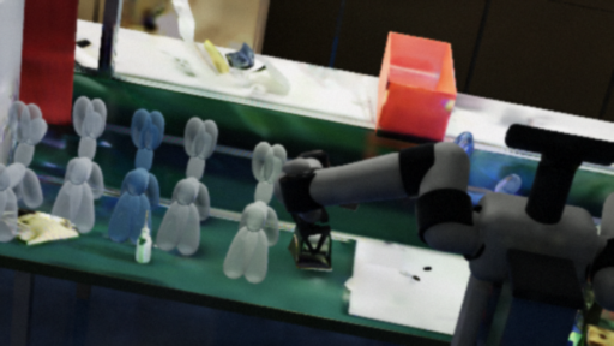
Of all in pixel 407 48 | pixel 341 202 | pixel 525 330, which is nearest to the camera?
pixel 525 330

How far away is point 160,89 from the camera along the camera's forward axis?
323.4 cm

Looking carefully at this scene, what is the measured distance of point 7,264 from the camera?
231.9 cm

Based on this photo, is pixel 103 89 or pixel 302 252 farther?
pixel 103 89

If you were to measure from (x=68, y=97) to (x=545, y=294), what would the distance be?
158.5 cm

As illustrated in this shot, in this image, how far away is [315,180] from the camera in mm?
1946

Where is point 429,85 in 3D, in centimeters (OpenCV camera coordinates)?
(39.8, -28.2, 357.8)

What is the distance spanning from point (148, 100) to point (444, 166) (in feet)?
4.865

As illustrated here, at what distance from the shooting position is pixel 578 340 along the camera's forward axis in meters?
2.343

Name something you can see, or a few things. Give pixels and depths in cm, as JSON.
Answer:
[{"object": "translucent grey figurine", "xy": [73, 201], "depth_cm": 242.2}, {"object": "yellow cloth", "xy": [32, 231], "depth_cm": 238.9}, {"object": "red crate", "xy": [404, 95], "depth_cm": 312.9}]

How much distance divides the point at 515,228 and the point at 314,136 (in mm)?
1385

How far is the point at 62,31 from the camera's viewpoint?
9.120 feet

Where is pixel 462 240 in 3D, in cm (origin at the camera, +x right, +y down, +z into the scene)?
(25.4, 11.1, 180.5)

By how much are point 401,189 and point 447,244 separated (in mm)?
140

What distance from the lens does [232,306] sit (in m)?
2.316

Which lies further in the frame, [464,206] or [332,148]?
[332,148]

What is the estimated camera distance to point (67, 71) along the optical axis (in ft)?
9.270

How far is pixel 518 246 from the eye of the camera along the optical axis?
1.800m
